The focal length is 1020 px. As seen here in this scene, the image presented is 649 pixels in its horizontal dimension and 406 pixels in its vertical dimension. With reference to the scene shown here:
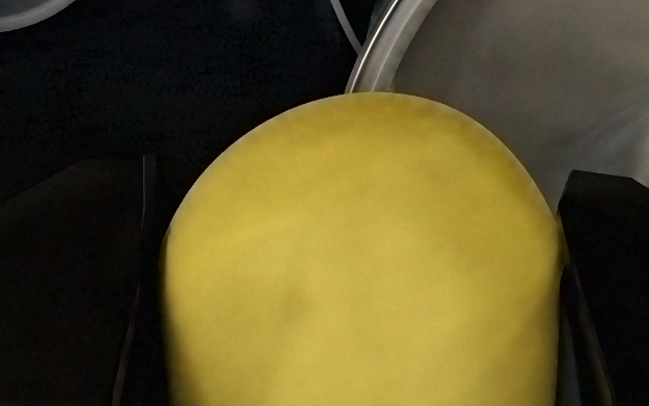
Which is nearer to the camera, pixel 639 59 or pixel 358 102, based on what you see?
pixel 358 102

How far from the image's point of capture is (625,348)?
0.061 m

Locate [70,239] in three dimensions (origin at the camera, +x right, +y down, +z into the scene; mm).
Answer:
(-18, 3, 71)

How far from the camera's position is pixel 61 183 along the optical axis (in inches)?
2.97

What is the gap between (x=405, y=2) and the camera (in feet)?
0.331

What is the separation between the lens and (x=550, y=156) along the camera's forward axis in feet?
0.480

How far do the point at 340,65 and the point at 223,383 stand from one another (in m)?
0.081

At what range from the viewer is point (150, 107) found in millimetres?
144

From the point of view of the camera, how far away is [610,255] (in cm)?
6.9

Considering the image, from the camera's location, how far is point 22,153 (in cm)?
14.9

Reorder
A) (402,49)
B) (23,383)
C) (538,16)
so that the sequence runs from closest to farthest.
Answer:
(23,383) → (402,49) → (538,16)

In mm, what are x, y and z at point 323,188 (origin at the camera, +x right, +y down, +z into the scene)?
(0, -1, 65)

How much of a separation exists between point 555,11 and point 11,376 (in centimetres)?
9.4

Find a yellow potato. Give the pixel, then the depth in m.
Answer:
[362, 329], 0.062 m

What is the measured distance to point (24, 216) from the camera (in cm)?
7.3

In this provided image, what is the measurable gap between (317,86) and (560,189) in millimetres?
39

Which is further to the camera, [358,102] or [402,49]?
[402,49]

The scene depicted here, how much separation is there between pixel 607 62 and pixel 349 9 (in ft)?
0.116
